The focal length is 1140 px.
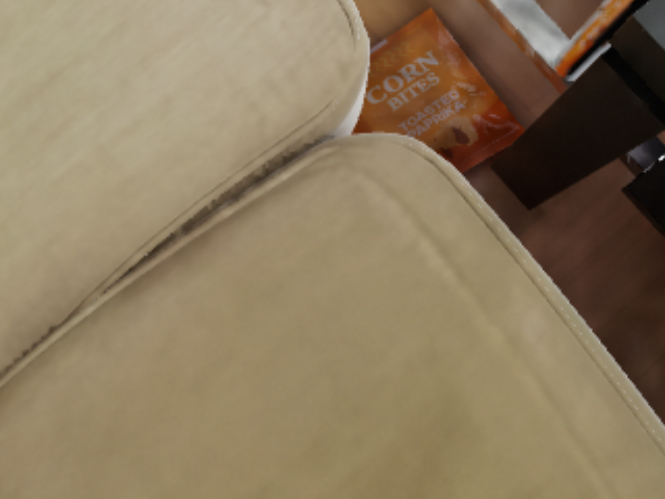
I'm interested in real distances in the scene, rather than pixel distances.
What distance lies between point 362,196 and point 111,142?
0.123 meters

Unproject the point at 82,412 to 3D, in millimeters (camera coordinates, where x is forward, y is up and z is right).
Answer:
(519, -75, -116)

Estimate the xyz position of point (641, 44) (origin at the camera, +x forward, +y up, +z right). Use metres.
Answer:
(0.568, 0.100, 0.150)

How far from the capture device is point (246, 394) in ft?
1.701

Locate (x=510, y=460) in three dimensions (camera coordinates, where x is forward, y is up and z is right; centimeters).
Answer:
(52.0, -9.5, 8.0)

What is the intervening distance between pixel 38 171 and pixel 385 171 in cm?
16.6

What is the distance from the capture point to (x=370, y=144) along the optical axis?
0.545 m

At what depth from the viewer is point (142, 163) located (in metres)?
0.537

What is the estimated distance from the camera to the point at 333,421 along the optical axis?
1.700 ft

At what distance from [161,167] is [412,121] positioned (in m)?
0.470

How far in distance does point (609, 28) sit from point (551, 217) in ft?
0.951

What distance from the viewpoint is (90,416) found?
20.41 inches

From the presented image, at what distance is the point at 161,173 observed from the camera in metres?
0.537

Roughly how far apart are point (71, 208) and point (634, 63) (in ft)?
0.963

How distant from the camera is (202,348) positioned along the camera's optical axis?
521 mm

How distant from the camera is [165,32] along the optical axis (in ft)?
1.789

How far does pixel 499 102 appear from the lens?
0.990m

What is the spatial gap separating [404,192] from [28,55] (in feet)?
0.638
